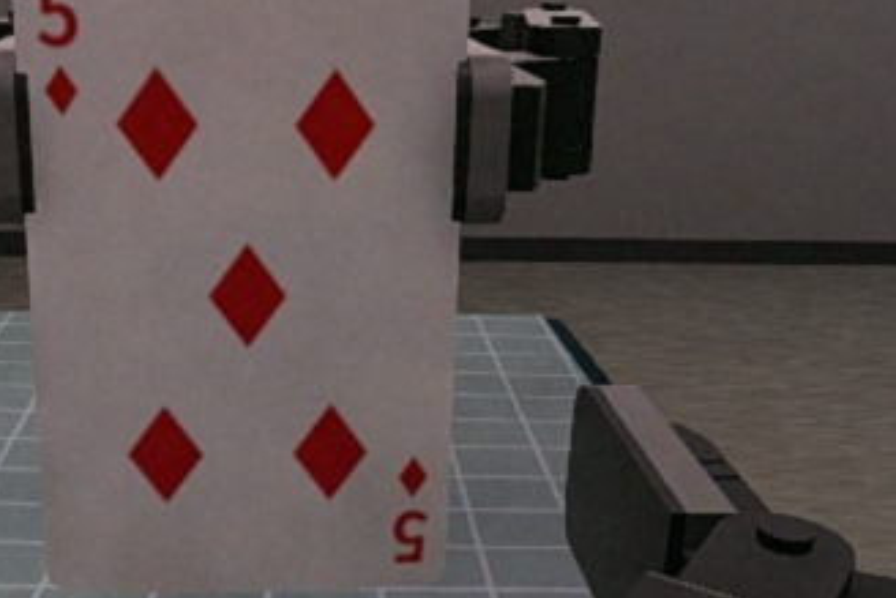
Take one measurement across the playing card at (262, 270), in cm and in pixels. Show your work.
Actual span ≈ 5.5 cm
Edge pixels: (28, 270), (458, 270)
Span in pixels = 458 - 28 = 430 px
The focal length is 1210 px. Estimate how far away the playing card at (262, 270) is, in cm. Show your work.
Distance from the camera = focal length × actual span / span in pixels = 1210 × 5.5 / 430 = 15.5 cm
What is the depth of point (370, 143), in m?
0.152
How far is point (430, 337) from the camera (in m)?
0.160
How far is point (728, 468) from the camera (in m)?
0.135
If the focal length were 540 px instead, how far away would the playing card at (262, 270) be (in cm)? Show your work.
Distance from the camera = focal length × actual span / span in pixels = 540 × 5.5 / 430 = 6.9 cm
